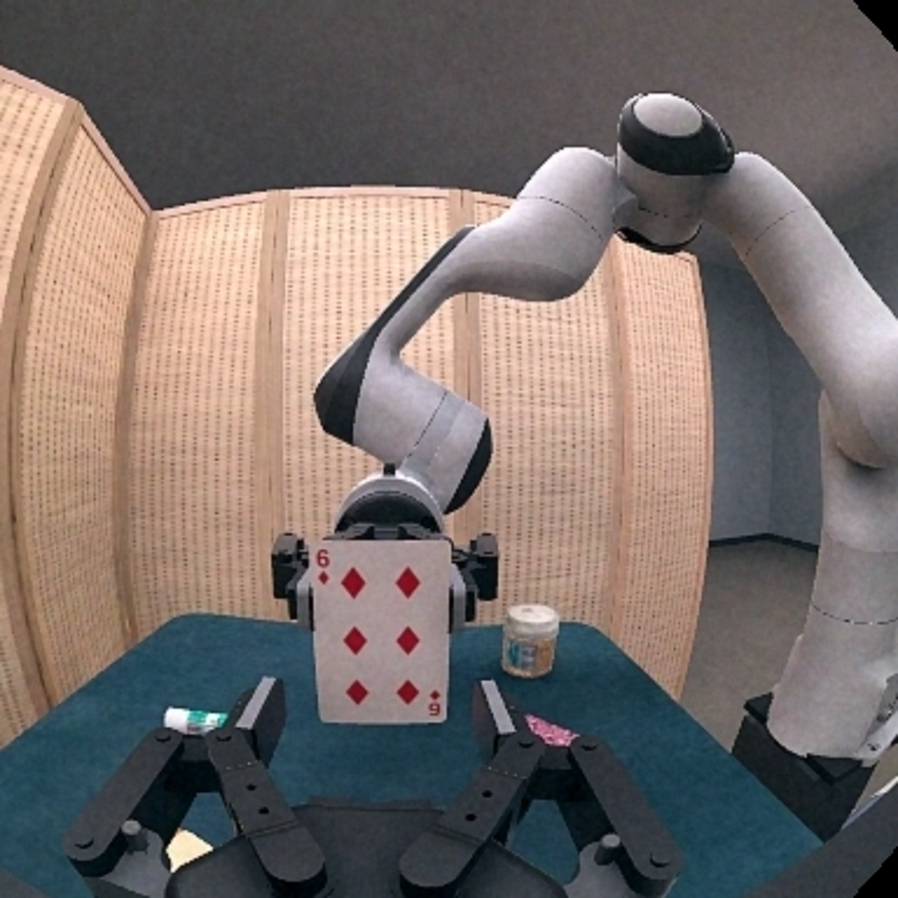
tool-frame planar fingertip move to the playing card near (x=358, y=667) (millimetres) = left 9 / up 4
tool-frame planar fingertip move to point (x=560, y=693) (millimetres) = right 205 / down 202
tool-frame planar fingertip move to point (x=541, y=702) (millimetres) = right 176 / down 202
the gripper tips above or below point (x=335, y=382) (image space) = below
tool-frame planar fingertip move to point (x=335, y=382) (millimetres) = left 47 / up 153
